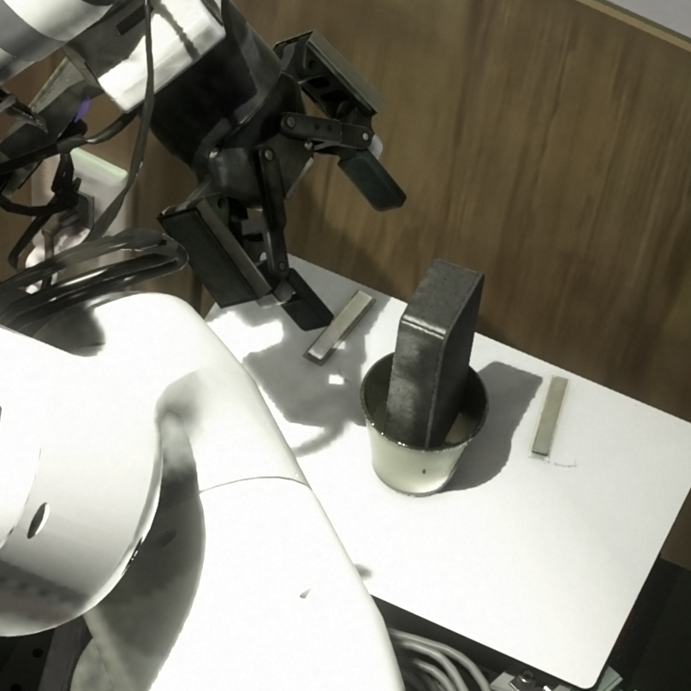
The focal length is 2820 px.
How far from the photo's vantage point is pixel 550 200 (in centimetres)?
188.2

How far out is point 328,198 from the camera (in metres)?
2.002

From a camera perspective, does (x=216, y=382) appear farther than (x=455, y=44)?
No

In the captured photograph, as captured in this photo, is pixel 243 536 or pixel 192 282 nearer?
pixel 243 536

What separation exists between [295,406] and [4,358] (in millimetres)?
648

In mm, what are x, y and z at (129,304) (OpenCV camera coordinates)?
(-91, -17, 1192)

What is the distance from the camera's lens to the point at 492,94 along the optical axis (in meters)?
1.833

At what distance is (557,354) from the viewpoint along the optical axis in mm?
2001

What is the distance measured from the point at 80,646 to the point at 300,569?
44.6 centimetres

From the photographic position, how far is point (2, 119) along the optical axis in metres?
2.135

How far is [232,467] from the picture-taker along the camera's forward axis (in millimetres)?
1143

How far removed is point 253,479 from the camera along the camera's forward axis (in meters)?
1.146

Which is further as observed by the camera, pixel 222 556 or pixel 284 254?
pixel 284 254

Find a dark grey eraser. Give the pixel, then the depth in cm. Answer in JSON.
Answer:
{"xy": [430, 334], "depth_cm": 147.8}

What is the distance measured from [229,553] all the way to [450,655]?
471 mm

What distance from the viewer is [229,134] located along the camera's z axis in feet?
4.680

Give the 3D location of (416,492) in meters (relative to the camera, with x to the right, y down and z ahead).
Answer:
(0.040, 0.083, 1.595)

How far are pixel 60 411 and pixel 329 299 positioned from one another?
0.686 meters
